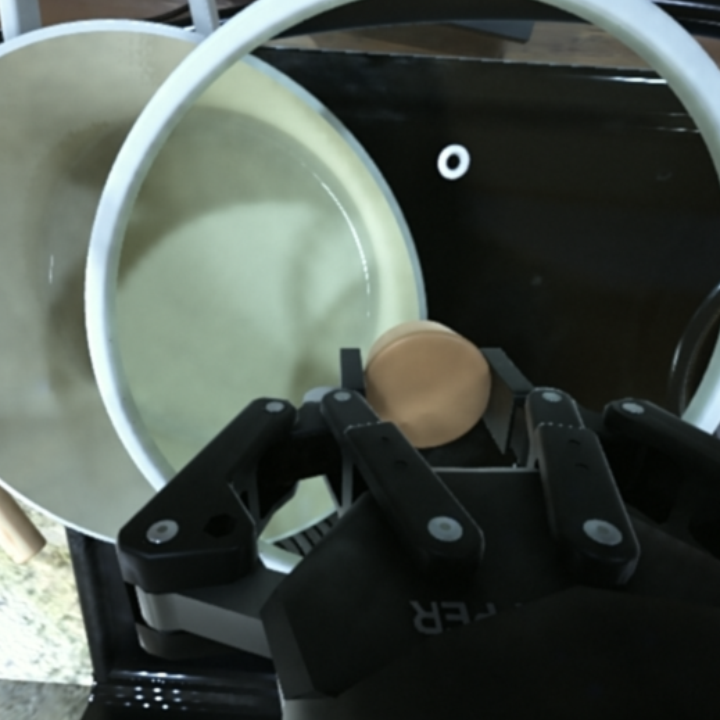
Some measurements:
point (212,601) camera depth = 7.5 cm
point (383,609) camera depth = 6.8 cm
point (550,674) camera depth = 3.9 cm
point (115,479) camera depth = 27.2 cm
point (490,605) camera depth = 7.0 cm
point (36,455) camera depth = 24.8 cm
